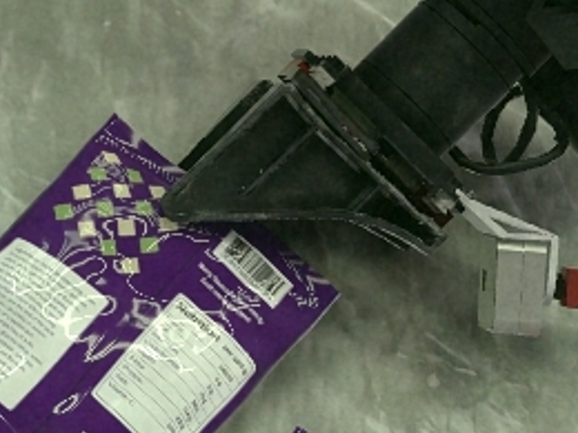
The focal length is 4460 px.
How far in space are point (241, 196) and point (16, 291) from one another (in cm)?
10.6

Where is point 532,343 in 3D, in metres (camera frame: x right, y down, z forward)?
(0.112, 0.058, 2.047)

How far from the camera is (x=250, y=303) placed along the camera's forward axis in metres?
1.950

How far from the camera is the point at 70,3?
202.5 cm

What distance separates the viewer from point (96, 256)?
1.940 metres

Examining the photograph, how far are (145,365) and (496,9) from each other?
0.722 ft

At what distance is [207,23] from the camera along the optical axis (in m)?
2.047

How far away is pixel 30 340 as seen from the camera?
1.924 metres

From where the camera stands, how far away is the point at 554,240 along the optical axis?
77.15 inches

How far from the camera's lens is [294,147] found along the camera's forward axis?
1.932 meters

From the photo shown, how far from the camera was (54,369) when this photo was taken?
1.923 m

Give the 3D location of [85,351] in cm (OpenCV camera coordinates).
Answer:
(-8.8, 5.9, 192.7)
